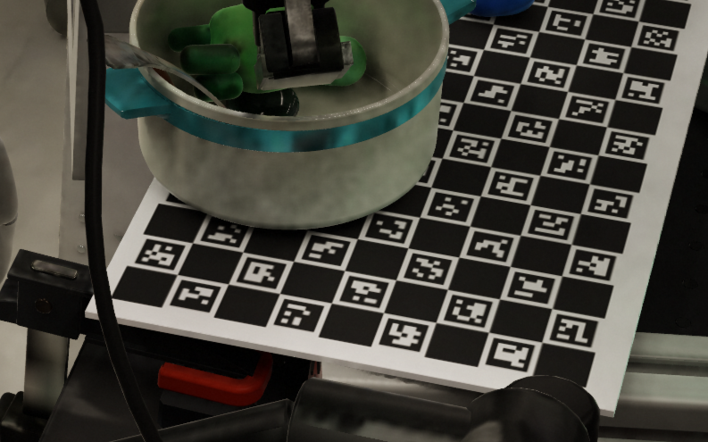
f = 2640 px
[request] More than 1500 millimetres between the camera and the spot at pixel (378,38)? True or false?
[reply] false
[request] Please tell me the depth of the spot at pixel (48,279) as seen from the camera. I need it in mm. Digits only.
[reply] 1006
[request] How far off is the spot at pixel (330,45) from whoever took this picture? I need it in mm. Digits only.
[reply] 931
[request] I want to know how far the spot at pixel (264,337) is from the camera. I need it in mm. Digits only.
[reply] 980
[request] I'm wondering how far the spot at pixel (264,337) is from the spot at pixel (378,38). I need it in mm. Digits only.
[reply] 169
